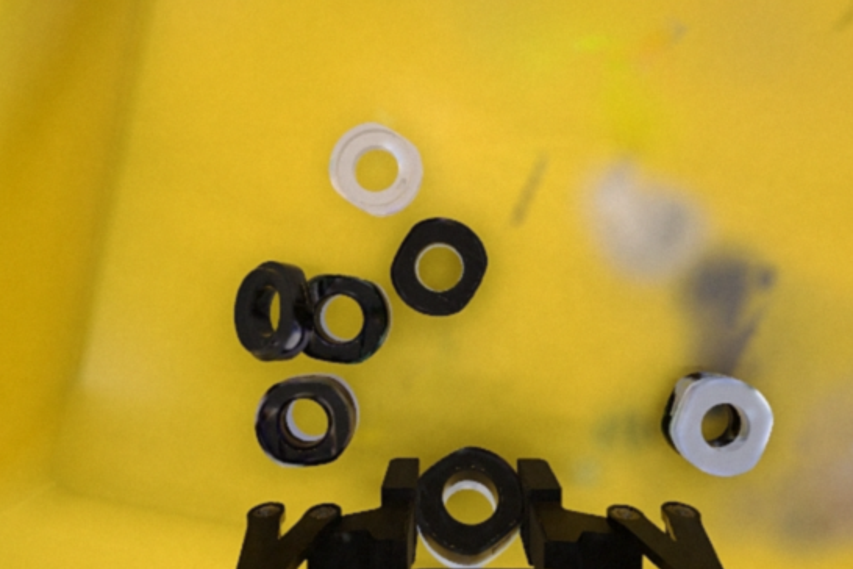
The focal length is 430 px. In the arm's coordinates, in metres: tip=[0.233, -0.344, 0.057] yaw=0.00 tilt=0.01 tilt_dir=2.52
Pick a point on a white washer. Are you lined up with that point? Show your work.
White washer: pixel (346, 160)
Going straight down, the gripper lands at: (467, 471)
Offset right in the picture ≈ -0.035 m
Offset up in the picture ≈ 0.093 m
Picture right, in the arm's axes = (cos(yaw), sin(yaw)) = (cos(0.00), sin(0.00)) = (1.000, 0.000)
Picture up, in the arm's axes = (-sin(yaw), cos(yaw)) = (0.000, 1.000)
Move = offset right × picture right + offset up × picture up = -0.035 × (1.000, 0.000) + 0.093 × (0.000, 1.000) = (-0.035, 0.093) m
New position = tip + move = (0.233, -0.344) + (-0.035, 0.093) = (0.198, -0.251) m
Distance to move = √((-0.035)² + 0.093²) = 0.099 m
Lined up (within 0.02 m)? 0.099 ≥ 0.02, so no
